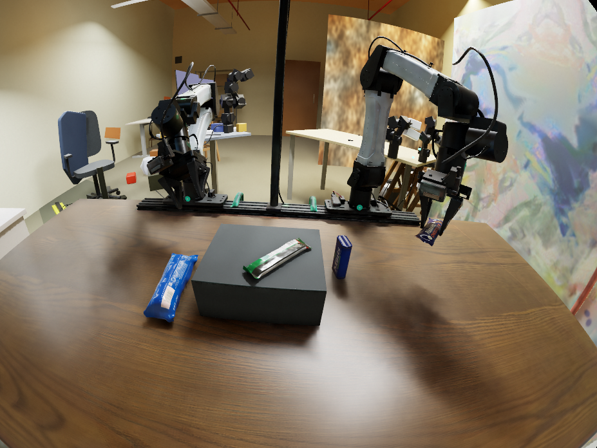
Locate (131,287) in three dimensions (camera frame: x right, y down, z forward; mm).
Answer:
(-331, 125, 429)

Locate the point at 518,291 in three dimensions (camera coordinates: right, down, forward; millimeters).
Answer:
(561, 166, 478)

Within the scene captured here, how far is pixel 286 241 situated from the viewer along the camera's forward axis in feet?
1.555

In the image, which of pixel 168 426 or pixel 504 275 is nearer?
pixel 168 426

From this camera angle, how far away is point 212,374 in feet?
0.992

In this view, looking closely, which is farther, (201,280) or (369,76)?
(369,76)

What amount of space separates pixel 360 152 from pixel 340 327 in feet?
1.491

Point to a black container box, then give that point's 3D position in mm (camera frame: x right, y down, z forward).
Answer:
(228,251), at (-119, 47, 433)

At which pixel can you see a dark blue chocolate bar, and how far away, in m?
[432,230], 0.421 m

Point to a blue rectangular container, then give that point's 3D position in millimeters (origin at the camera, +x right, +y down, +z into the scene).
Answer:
(342, 264), at (86, 79, 495)

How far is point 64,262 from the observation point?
453mm

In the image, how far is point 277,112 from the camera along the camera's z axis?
2.059 feet

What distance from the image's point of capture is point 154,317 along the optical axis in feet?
1.184

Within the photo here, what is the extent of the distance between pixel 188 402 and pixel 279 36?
767mm

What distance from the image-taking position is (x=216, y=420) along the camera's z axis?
243 mm

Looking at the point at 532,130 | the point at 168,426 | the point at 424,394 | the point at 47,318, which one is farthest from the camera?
the point at 532,130

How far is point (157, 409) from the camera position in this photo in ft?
0.778

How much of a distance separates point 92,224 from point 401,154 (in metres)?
1.971

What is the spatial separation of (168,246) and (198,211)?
0.620 ft

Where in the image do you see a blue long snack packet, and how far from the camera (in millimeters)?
(176, 286), 409 millimeters

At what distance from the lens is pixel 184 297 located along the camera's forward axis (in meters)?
0.430
